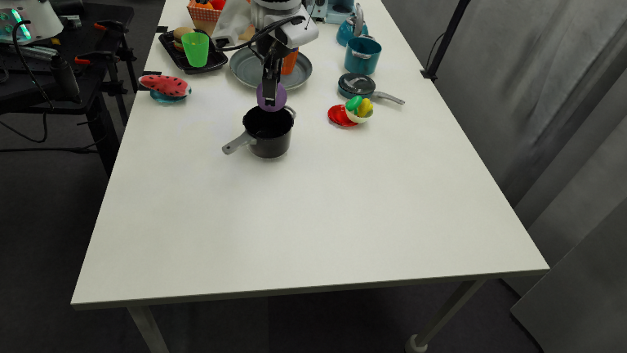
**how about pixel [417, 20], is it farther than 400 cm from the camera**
Nope

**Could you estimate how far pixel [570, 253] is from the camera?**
Approx. 124.3 cm

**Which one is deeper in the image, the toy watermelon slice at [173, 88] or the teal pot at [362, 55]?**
The teal pot

